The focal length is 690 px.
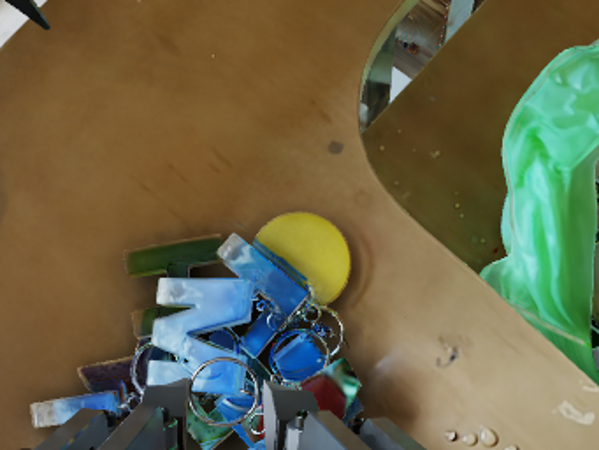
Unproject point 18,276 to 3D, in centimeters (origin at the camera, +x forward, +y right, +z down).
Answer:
(31.0, -13.5, 2.4)

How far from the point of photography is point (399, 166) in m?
0.378

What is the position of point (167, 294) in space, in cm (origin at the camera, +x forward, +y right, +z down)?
(27.8, -5.4, 2.9)

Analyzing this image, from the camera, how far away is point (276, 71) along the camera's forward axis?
13.05 inches

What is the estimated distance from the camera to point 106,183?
0.321 metres

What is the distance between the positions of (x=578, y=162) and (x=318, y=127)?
0.120 m

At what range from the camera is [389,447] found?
0.452 feet

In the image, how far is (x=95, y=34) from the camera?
0.347m

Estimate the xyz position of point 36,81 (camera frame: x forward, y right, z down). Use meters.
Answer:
(0.341, -0.138, -0.079)

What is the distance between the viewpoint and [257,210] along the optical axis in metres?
0.311

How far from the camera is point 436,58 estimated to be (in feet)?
1.301

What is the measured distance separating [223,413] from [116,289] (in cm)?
8.2

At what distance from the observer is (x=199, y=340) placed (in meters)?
0.267

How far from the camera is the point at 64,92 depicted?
33.8 centimetres

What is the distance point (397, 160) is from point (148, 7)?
0.159m

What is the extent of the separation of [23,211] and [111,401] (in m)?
0.111
